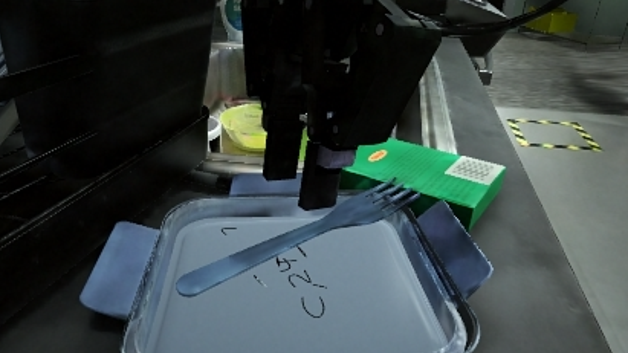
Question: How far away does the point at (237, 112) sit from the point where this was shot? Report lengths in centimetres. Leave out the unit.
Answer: 83.4

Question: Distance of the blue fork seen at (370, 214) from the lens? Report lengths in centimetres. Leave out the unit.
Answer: 30.7

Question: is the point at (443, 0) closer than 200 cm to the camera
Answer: Yes.

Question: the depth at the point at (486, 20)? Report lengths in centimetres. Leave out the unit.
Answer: 98.9

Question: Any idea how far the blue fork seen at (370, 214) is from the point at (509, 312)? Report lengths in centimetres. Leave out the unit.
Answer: 10.3

